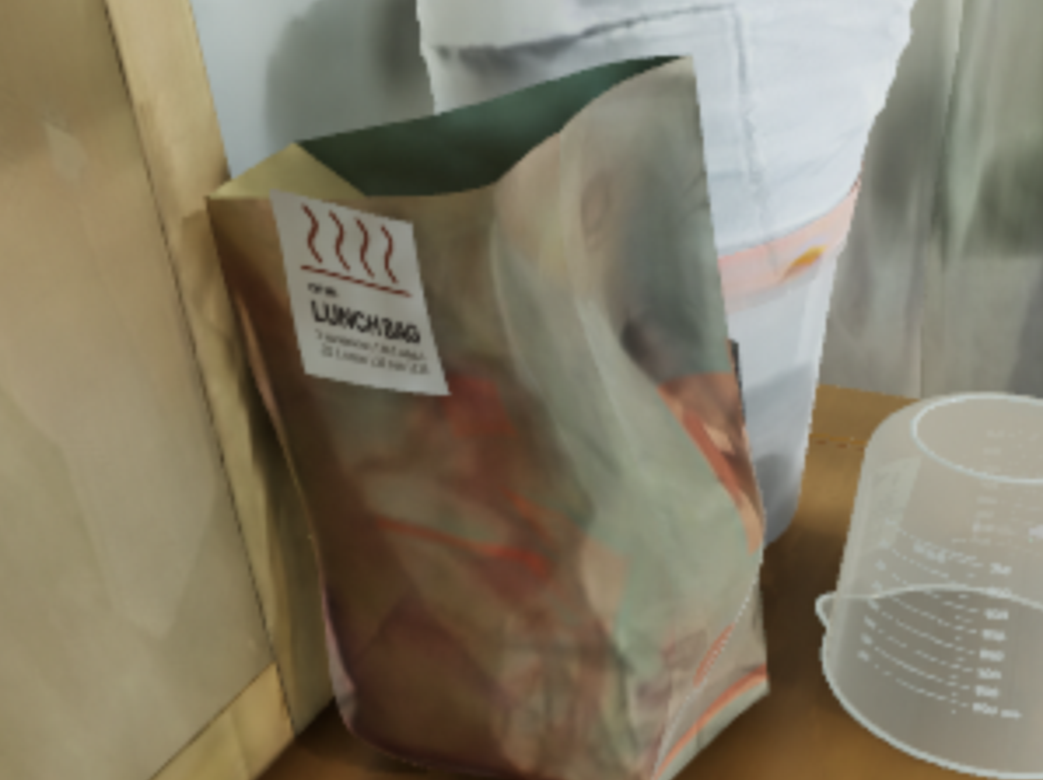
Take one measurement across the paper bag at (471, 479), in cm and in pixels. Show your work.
Actual size ≈ 18.4 cm
Edges: (308, 520), (745, 411)
Apparent size = sqrt((745 - 308)^2 + (520 - 411)^2) = 450 px
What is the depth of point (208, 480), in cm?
49.1
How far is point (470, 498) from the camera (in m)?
0.449
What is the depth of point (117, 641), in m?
0.455
